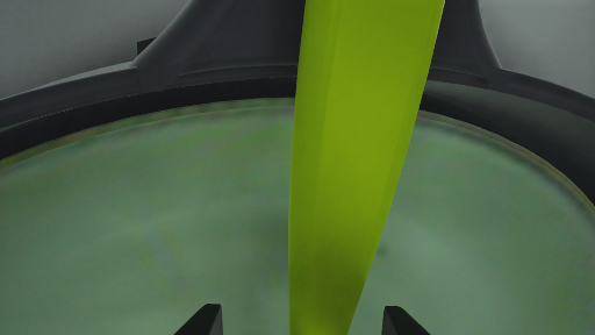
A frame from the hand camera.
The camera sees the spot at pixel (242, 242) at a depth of 4.6 in.
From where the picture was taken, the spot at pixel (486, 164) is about 4.3 in away.
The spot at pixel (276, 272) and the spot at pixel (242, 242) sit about 0.5 in from each other.
